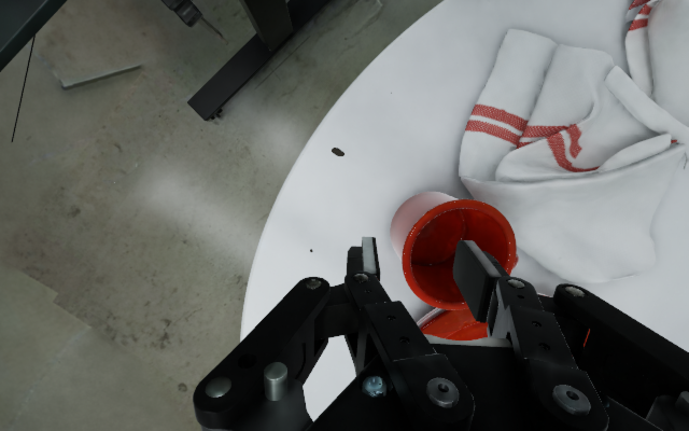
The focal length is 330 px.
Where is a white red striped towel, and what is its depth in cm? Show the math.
Location: (553, 142)
Endpoints: (537, 261), (608, 54)
Span in the image = √((608 - 537)² + (261 - 54)²) = 219 px
Real span ≈ 19.1 cm
Distance from the camera = focal length · real span / span in the image = 330 · 19.1 / 219 = 28.8 cm
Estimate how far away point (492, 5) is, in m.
0.292
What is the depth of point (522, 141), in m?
0.307
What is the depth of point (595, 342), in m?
0.102
